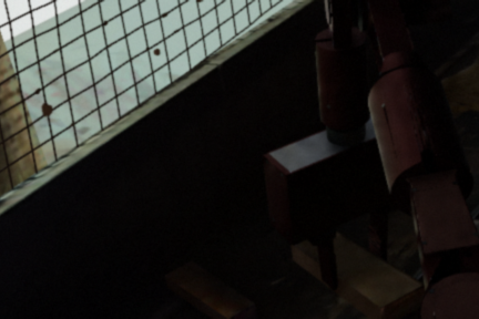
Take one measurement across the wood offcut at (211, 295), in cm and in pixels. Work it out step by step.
True size ≈ 4.6 cm
Edges: (201, 311), (221, 280)
Apparent size = √((221 - 201)² + (311 - 280)²) = 37 px
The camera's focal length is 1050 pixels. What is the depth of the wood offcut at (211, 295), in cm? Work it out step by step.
Depth = focal length · true size / apparent size = 1050 · 4.6 / 37 = 130.5 cm
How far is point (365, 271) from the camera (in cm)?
107.0
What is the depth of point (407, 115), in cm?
77.0
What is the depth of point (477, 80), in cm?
170.5
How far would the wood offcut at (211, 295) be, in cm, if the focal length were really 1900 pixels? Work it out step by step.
Depth = focal length · true size / apparent size = 1900 · 4.6 / 37 = 236.2 cm
